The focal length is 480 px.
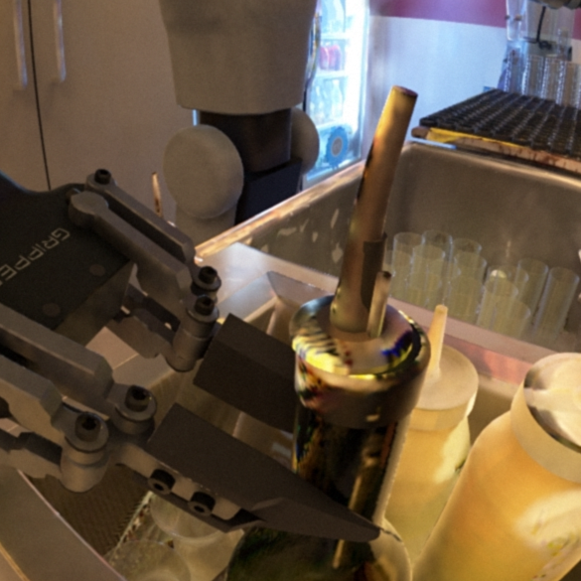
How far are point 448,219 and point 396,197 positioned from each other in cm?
12.5

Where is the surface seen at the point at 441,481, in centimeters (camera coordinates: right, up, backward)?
(7.2, -9.3, -21.3)

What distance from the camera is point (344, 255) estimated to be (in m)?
0.086

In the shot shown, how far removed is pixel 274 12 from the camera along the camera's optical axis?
57.4 centimetres

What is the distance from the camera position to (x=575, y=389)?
0.136 m

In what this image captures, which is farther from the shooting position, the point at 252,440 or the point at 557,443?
the point at 252,440

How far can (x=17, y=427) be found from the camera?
0.205 m

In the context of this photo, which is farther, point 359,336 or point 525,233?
point 525,233

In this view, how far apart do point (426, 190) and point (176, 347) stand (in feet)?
3.030

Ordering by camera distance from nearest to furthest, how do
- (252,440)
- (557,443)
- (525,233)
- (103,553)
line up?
(557,443) < (103,553) < (252,440) < (525,233)

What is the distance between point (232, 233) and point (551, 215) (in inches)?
25.31

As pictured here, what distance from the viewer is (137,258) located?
0.125 metres

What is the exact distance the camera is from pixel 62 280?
4.35 inches

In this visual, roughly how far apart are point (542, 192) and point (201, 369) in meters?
0.886

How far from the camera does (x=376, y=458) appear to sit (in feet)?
0.321

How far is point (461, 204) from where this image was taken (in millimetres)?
937

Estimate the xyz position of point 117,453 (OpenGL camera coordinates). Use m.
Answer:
(-0.036, -0.036, -0.096)

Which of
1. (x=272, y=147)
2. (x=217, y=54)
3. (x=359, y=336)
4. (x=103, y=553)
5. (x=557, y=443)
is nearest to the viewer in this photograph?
(x=359, y=336)

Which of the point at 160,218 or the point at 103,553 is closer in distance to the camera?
the point at 160,218

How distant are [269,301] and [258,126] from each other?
1.474 feet

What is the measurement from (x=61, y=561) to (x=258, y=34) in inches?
24.78

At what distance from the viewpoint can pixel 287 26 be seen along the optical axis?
0.612 meters

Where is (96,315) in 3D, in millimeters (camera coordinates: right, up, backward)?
(-53, -8, -124)
